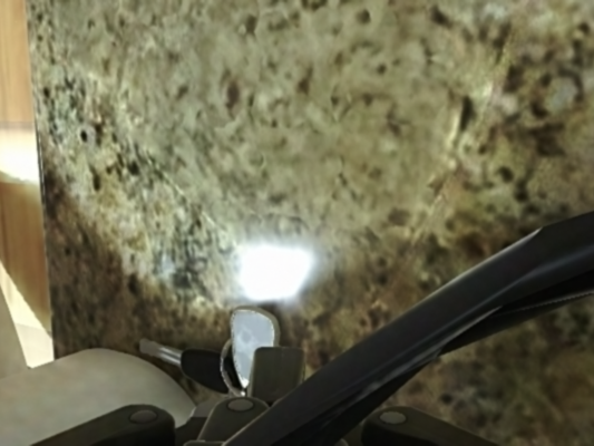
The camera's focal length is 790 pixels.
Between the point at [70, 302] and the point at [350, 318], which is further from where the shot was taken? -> The point at [70, 302] is more distant.
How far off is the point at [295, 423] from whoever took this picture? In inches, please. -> The point at [295, 423] sits about 2.9 inches away.
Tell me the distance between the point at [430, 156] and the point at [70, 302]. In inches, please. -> Best guess: 8.5 inches.
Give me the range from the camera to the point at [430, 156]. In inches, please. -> Somewhere near 10.3 inches.
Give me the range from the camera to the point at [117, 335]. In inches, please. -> Its depth is about 14.8 inches.
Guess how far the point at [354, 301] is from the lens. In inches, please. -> Estimated at 11.4 inches.
